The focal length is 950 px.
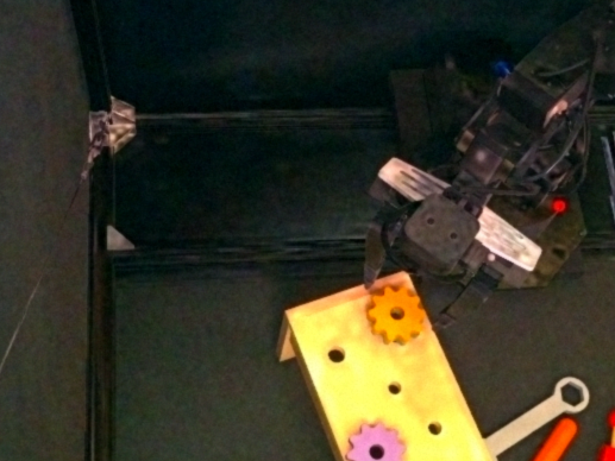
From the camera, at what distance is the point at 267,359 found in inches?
39.40

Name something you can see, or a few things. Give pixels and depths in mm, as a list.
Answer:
- purple gear (390,459): 832 mm
- orange screwdriver (556,442): 970 mm
- toy wrench (513,436): 979 mm

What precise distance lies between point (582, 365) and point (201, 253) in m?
0.431

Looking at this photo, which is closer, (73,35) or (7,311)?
(7,311)

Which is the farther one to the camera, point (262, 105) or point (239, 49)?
point (262, 105)

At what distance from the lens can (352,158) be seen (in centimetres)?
111.1

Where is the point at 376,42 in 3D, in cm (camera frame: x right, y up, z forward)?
(8.0, 21.7, 108.8)

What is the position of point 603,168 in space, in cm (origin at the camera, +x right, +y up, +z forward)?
(35.9, 7.6, 113.7)

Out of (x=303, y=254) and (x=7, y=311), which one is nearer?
(x=7, y=311)

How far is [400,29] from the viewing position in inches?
42.34

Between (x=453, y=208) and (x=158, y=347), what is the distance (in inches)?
16.23

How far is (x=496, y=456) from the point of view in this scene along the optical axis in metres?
0.979

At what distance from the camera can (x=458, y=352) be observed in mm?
1022

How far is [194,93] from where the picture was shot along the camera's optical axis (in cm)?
110.1

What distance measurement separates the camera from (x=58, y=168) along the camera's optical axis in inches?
31.55

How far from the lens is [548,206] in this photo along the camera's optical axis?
3.202 ft

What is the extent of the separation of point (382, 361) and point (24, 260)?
0.369 metres

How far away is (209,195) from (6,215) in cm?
50.6
